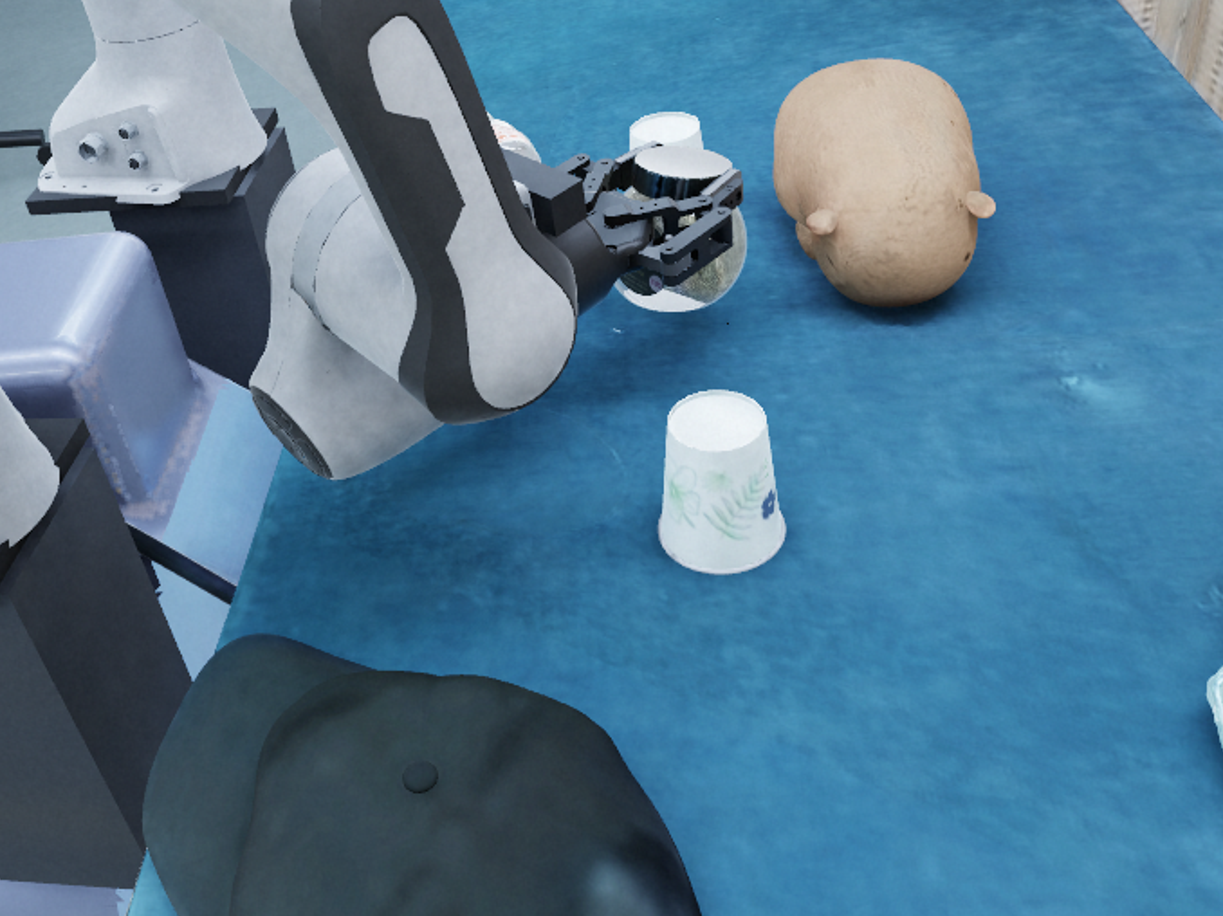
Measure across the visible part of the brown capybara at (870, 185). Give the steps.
True size ≈ 13.0 cm
Edge pixels: (787, 212), (973, 153)
Size in the image = √((973 − 787)² + (212 − 153)²) = 195 px
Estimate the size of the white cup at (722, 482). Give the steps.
True size ≈ 10.2 cm
Edge pixels: (722, 391), (722, 574)
Size in the image = 574 − 391 = 183 px
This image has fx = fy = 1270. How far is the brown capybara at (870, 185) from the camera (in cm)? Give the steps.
Depth = focal length × true size ÷ size in the image = 1270 × 13.0 ÷ 195 = 84.7 cm
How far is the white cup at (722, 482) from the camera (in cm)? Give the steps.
Depth = focal length × true size ÷ size in the image = 1270 × 10.2 ÷ 183 = 70.8 cm
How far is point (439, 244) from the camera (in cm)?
54.6
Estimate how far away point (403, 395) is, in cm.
69.3
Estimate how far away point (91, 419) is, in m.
0.98
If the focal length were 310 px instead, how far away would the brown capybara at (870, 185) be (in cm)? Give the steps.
Depth = focal length × true size ÷ size in the image = 310 × 13.0 ÷ 195 = 20.7 cm
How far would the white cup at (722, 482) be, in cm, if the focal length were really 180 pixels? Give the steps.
Depth = focal length × true size ÷ size in the image = 180 × 10.2 ÷ 183 = 10.0 cm
